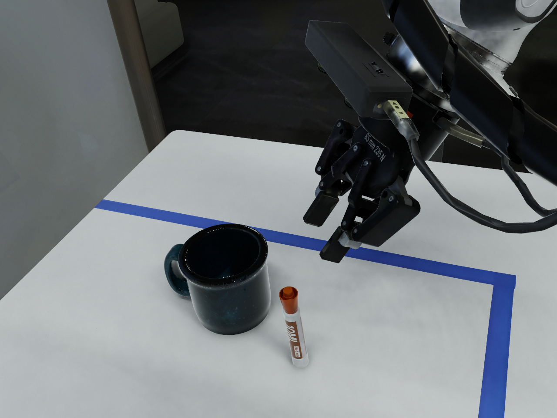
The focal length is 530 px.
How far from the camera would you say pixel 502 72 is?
1.358 feet

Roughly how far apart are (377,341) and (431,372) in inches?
2.66

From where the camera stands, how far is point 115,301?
27.39 inches

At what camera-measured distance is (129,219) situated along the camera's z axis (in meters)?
0.832

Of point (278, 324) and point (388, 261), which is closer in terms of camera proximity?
point (278, 324)

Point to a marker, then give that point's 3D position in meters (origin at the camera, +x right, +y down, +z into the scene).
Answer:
(292,334), at (0.015, 0.129, 0.550)

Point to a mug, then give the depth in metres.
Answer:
(225, 254), 0.672 metres

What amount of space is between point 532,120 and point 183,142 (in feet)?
2.975

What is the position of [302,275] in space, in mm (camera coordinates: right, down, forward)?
(32, 88, 703)

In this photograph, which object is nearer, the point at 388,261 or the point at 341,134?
the point at 341,134

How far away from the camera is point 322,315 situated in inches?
25.47

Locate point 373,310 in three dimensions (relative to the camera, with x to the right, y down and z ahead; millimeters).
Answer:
(114, 122, 647)

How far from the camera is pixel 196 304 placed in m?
0.622

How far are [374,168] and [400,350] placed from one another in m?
0.240

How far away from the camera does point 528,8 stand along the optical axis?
0.327m

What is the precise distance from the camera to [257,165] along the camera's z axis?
923mm

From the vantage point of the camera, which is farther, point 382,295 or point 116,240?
point 116,240

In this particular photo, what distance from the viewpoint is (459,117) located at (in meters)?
0.446

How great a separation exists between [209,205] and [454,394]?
1.501 feet
